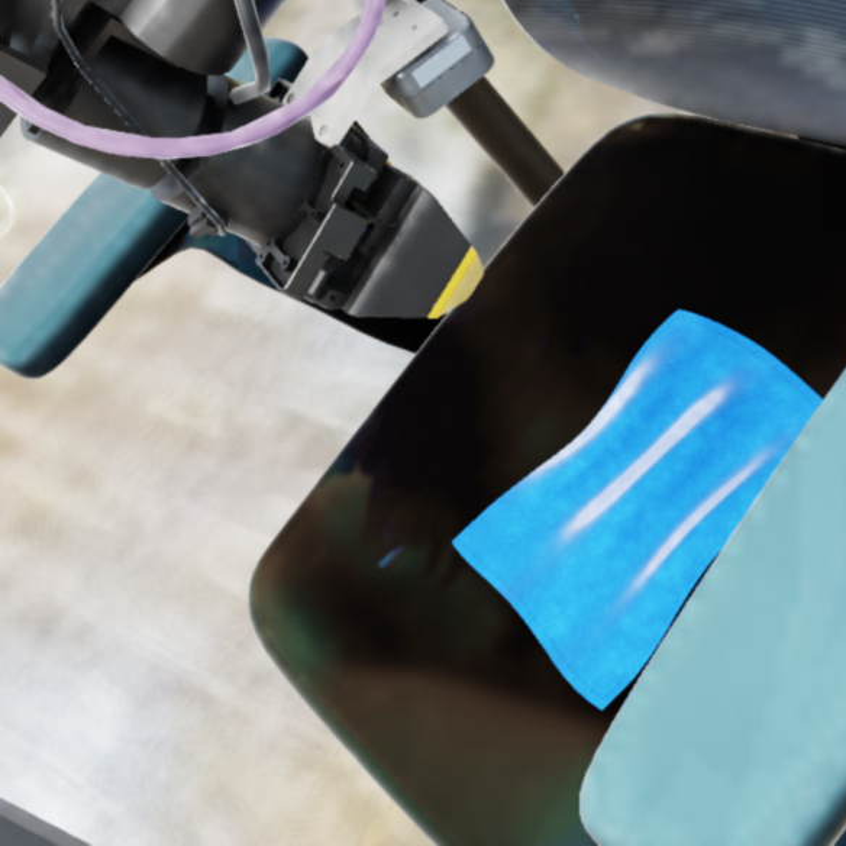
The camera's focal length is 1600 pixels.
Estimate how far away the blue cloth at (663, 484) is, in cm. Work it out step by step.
Physical span ≈ 20.0 cm
Edge pixels: (527, 625), (782, 362)
Apparent span = sqrt((782 - 527)^2 + (625 - 362)^2) = 366 px
Depth = focal length * physical span / apparent span = 1600 * 20.0 / 366 = 87.4 cm
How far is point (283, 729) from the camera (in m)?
1.72
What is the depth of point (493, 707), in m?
0.85
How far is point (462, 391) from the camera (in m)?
1.01
